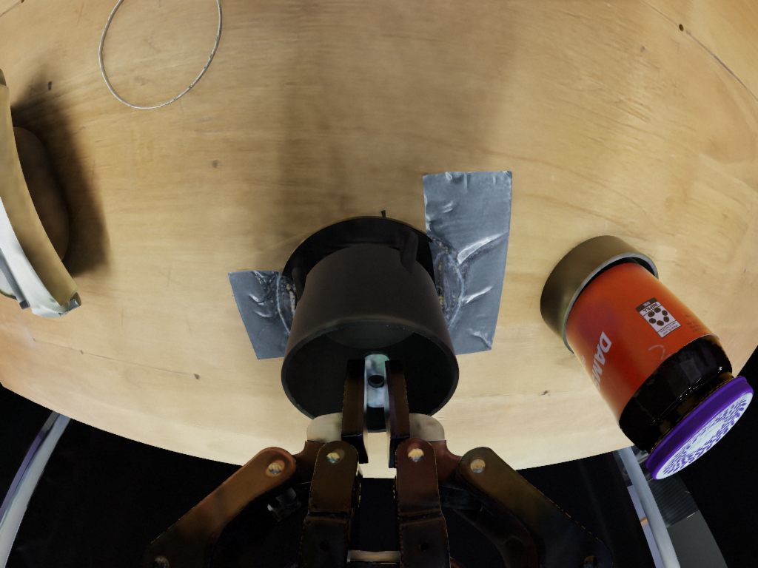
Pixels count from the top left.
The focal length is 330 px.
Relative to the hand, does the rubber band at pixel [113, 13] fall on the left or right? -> left
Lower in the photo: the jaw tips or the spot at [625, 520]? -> the spot at [625, 520]
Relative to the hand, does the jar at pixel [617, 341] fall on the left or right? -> right
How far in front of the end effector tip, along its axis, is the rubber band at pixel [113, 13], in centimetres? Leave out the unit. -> 6.7
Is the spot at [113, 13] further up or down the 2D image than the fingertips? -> up
